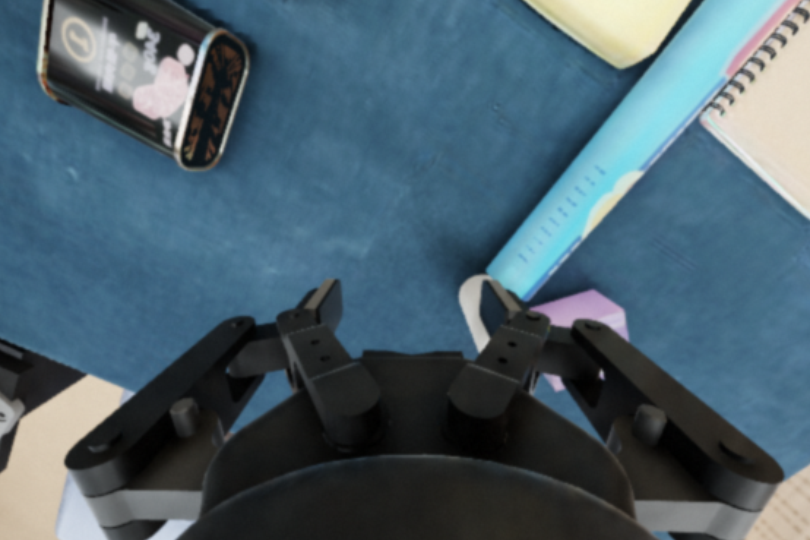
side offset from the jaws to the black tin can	17.7 cm to the left
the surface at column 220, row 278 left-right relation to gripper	left
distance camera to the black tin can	18.2 cm
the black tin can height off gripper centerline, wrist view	13.3 cm up
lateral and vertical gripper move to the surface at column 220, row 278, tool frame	18.7 cm to the left, then 3.9 cm down
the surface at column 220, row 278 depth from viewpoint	28.8 cm
